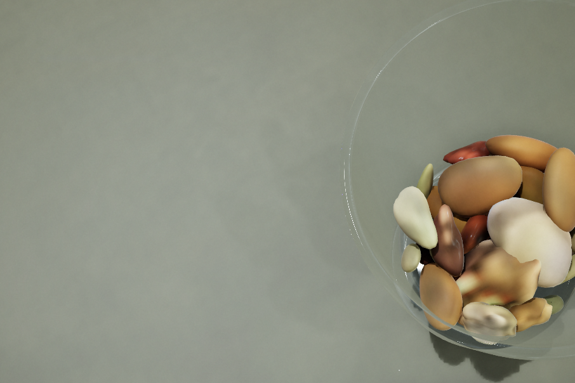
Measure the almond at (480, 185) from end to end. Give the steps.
Real span ≈ 2.1 cm
Endpoints: (439, 194), (522, 177)
Span in the image = √((522 − 439)² + (194 − 177)²) = 85 px
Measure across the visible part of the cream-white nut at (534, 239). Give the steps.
Real span ≈ 2.4 cm
Endpoints: (496, 203), (568, 271)
Span in the image = √((568 − 496)² + (271 − 203)²) = 99 px
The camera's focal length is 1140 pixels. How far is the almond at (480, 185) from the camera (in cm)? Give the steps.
Depth = focal length × real span / span in the image = 1140 × 2.1 / 85 = 28.2 cm
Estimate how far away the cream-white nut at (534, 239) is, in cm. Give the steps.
Depth = focal length × real span / span in the image = 1140 × 2.4 / 99 = 27.6 cm
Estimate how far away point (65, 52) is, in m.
0.329
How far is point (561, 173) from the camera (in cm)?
27.3
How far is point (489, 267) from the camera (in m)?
0.276
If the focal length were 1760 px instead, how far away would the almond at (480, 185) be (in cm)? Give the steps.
Depth = focal length × real span / span in the image = 1760 × 2.1 / 85 = 43.5 cm
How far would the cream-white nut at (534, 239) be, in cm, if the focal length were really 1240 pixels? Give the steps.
Depth = focal length × real span / span in the image = 1240 × 2.4 / 99 = 30.1 cm
